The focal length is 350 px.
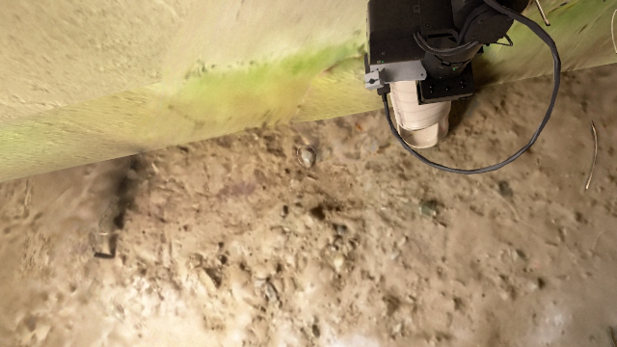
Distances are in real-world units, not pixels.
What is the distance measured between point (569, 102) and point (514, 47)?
20.7 centimetres

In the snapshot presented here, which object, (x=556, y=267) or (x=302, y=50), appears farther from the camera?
(x=556, y=267)

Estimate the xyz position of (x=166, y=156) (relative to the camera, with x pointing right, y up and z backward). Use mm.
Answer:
(-407, 48, -1011)

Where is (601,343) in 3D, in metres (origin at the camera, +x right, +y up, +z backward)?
(0.529, -0.308, -0.638)

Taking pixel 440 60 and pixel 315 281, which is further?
pixel 315 281

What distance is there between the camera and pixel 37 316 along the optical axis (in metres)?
1.066

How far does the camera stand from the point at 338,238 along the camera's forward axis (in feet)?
2.652

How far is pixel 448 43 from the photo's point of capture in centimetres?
36.1

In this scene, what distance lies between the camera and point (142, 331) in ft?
3.068

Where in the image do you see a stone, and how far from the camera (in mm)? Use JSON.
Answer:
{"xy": [307, 152], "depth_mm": 866}

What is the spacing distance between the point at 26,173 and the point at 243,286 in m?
0.843

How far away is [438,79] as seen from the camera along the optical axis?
1.488 ft

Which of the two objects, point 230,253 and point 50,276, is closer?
point 230,253

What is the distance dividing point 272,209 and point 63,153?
2.016 feet

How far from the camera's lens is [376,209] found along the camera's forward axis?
0.802 m

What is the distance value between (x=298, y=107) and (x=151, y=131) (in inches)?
14.79

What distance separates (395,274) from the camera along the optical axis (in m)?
0.772

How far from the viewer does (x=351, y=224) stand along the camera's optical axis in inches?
31.94
